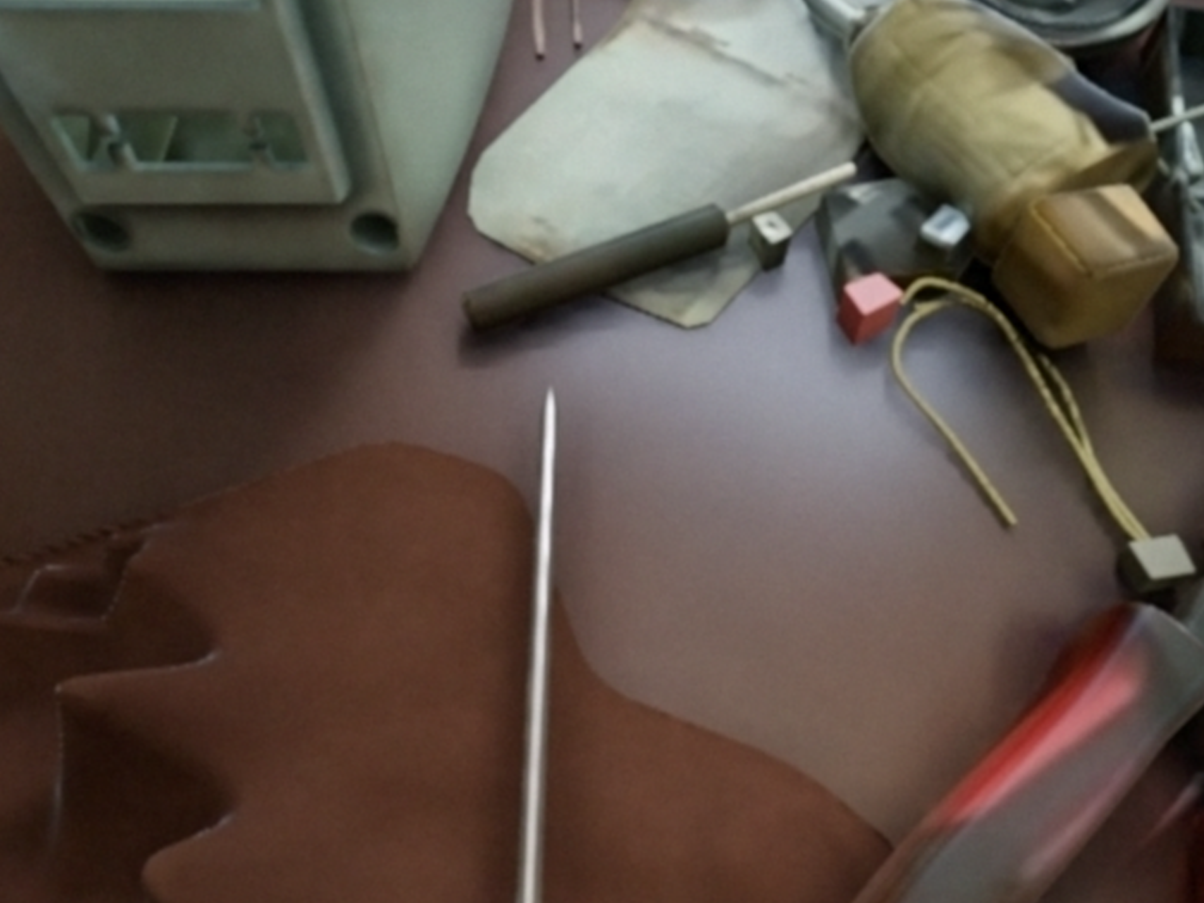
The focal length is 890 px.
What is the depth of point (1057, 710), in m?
0.123
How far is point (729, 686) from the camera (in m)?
0.146
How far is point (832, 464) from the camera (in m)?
0.165
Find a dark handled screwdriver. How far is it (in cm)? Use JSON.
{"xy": [615, 263], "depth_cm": 17.5}
